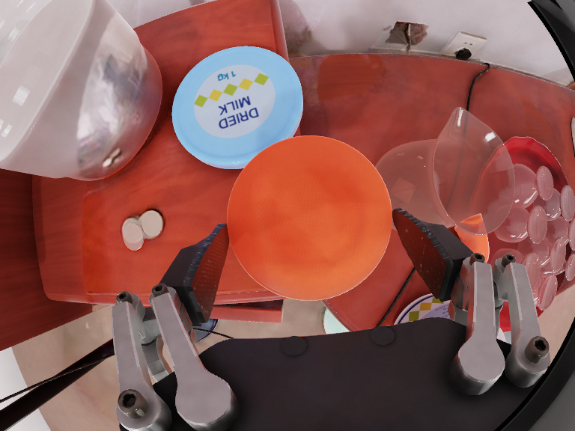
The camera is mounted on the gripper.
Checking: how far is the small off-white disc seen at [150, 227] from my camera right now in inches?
Looks like 8.4 in.

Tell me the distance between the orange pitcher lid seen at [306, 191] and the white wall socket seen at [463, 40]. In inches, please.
I'd say 21.7 in.

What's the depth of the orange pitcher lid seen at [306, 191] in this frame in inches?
5.0 in, roughly.

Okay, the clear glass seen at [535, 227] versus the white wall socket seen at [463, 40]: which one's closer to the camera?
The clear glass is in front.

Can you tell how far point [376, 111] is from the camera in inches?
Around 14.0 in.

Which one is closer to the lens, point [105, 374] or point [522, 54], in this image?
Point [522, 54].

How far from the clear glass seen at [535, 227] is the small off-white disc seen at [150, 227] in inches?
The distance is about 20.0 in.

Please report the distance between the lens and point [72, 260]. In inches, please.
I'd estimate 8.7 in.

